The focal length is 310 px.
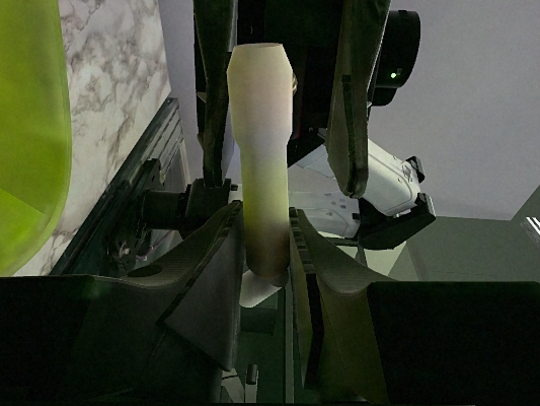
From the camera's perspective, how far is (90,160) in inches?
15.04

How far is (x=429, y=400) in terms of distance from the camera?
29 mm

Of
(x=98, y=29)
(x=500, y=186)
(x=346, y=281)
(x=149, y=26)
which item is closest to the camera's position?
(x=346, y=281)

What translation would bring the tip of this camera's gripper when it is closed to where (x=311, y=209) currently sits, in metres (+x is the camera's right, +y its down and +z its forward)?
(0.063, 0.010, 0.320)

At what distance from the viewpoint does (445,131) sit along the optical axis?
2.426 ft

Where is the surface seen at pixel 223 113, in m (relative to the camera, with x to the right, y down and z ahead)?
(-0.018, -0.034, 0.119)

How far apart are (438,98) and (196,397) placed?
769 millimetres

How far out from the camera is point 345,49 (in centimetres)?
14.3

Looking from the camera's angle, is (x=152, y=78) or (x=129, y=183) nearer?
(x=129, y=183)

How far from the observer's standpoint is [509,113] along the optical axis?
27.69 inches

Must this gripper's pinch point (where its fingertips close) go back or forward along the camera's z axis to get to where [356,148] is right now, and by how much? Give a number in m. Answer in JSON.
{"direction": "back", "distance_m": 0.028}

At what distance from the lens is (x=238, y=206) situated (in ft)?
0.444

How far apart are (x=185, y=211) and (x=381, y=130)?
20.00 inches

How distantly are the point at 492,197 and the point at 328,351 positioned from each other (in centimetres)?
100.1

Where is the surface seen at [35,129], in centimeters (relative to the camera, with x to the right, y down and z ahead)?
(-15.4, -4.8, 20.5)

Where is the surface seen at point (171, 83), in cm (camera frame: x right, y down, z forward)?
(-21.6, -26.1, 68.6)

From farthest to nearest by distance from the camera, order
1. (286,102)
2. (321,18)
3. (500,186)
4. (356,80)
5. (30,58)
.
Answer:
(500,186), (30,58), (321,18), (356,80), (286,102)

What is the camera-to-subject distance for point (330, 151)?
15.1 centimetres

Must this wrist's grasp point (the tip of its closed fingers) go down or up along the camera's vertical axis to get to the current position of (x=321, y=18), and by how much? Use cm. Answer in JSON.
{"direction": "up", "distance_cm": 9.4}

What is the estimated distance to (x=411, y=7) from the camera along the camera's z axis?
1.883ft

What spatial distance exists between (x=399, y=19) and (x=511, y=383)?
0.864 feet

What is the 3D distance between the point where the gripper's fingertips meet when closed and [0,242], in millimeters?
160

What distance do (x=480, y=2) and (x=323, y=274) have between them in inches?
28.17

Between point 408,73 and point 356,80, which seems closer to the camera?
point 356,80

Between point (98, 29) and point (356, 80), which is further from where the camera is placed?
point (98, 29)

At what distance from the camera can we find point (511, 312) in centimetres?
3.3

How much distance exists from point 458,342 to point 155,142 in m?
0.618
